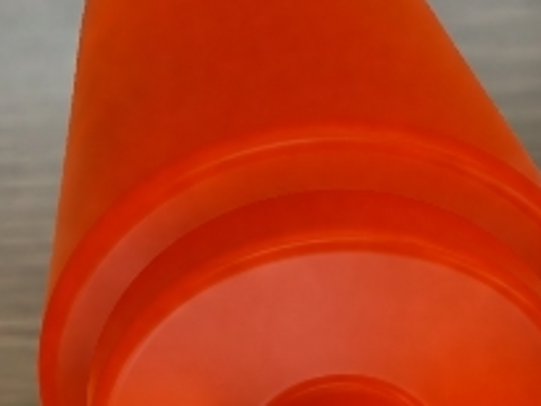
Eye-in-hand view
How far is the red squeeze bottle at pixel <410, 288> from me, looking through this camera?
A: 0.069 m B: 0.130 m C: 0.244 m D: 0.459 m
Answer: A: 0.069 m
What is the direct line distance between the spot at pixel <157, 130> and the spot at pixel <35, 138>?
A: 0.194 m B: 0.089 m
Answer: B: 0.089 m
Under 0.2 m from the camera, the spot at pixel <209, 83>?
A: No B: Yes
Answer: B: Yes
